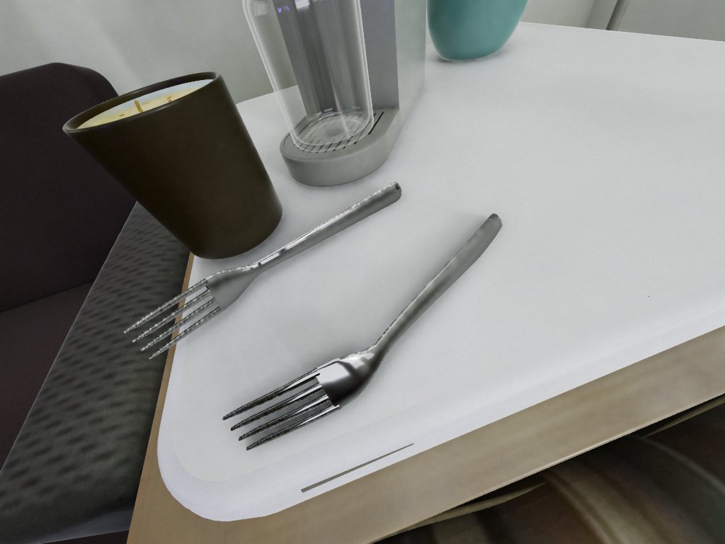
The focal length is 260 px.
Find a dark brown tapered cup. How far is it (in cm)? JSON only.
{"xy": [219, 181], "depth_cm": 15.6}
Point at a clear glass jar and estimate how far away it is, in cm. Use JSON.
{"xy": [319, 100], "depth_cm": 19.1}
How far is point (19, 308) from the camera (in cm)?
60.6
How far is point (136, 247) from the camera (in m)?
0.344
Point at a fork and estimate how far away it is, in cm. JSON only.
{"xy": [364, 366], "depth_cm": 11.4}
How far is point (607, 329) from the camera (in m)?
0.119
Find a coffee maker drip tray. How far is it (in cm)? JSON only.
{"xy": [328, 177], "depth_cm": 22.8}
